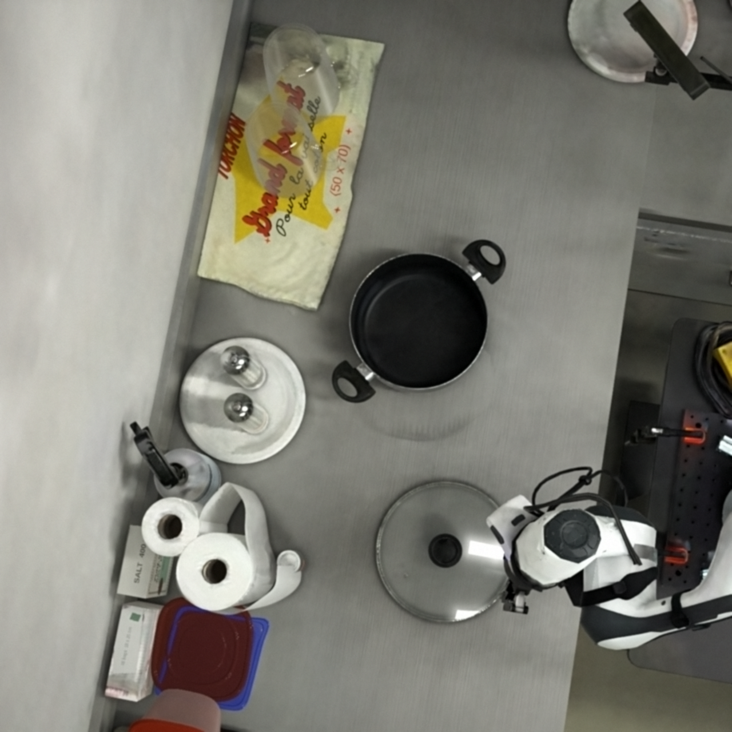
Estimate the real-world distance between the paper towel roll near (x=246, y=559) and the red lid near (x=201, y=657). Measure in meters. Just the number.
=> 0.28
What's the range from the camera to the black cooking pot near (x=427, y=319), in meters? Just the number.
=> 2.40
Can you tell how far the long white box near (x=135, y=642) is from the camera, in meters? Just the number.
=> 2.24
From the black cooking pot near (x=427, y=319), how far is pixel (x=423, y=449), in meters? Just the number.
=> 0.24
